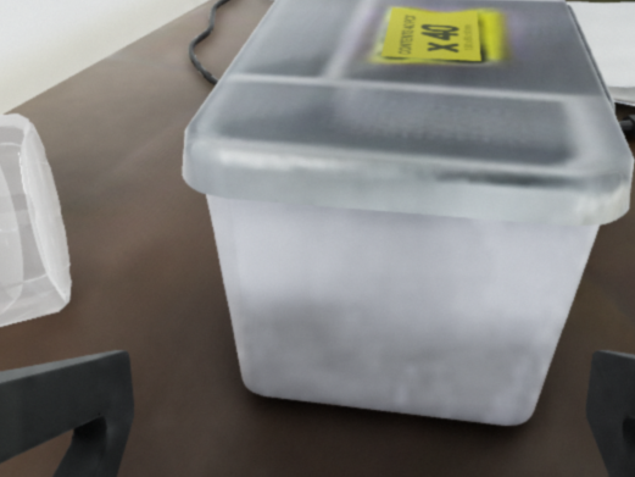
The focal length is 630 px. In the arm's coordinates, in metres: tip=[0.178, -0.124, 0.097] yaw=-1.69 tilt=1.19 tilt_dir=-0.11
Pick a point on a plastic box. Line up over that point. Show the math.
Plastic box: pixel (358, 197)
Spot straight below the gripper: below the image
Gap right in the image: about 0.000 m
Gap up in the image: about 0.022 m
Image right, in the arm's axes = (cos(yaw), sin(yaw)) = (cos(-1.69), sin(-1.69)) = (-0.119, -0.993)
Image up, in the arm's axes = (-sin(yaw), cos(yaw)) = (0.993, -0.119)
Move = gap right * image right + gap up * image up = 0.000 * (-0.119, -0.993) + 0.022 * (0.993, -0.119) = (0.022, -0.003) m
New position = tip + move = (0.178, -0.124) + (0.022, -0.003) = (0.200, -0.127) m
Length of the move = sqrt(0.022^2 + (-0.003)^2) = 0.022 m
Lined up before the move (within 0.02 m)? 0.022 >= 0.02, so no
